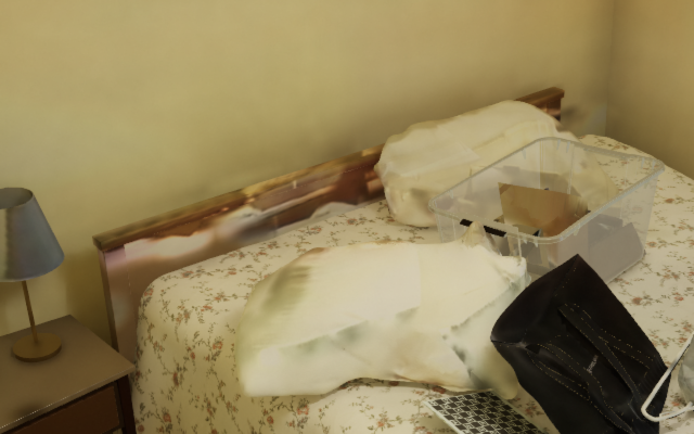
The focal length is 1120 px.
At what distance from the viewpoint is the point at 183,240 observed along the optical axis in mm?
3090

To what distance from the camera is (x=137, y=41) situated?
3015 mm

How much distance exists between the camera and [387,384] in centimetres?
256.5

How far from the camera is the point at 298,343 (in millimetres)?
2490

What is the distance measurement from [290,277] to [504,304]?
49.9 centimetres

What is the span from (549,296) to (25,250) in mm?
1304

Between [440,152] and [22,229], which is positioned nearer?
[22,229]

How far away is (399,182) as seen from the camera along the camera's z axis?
3.231m

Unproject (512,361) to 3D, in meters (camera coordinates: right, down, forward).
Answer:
(0.329, 0.288, 2.226)

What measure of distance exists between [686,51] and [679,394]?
61.33 inches

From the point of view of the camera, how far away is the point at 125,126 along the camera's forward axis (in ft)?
10.135

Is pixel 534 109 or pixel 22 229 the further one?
pixel 534 109

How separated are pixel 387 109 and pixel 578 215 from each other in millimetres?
886

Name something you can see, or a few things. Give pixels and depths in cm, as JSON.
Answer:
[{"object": "bedside lamp", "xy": [20, 226], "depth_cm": 280.4}, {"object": "black bag", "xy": [560, 356], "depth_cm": 230.2}, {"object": "white pillow", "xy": [309, 332], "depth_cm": 249.7}]

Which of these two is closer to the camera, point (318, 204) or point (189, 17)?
point (189, 17)

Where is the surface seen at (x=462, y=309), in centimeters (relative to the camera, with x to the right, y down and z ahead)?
(25.8, 20.7, 250.0)

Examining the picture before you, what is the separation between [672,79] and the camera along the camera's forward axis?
375.1 cm

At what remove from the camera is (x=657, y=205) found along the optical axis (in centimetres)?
335.2
